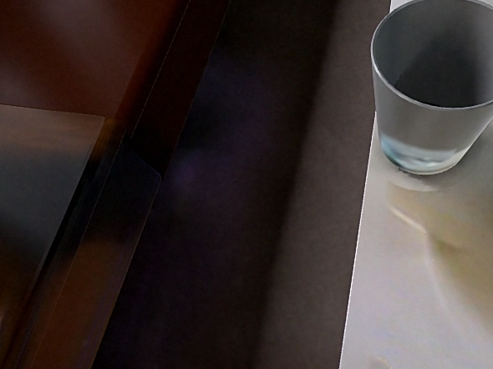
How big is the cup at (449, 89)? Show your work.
Real size ≈ 9.0 cm
Endpoints: (375, 31), (490, 121)
Size in pixels = sqrt((490 - 375)^2 + (121 - 31)^2) = 146 px
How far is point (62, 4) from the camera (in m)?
0.681
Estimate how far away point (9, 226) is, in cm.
51.5
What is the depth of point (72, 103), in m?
0.598
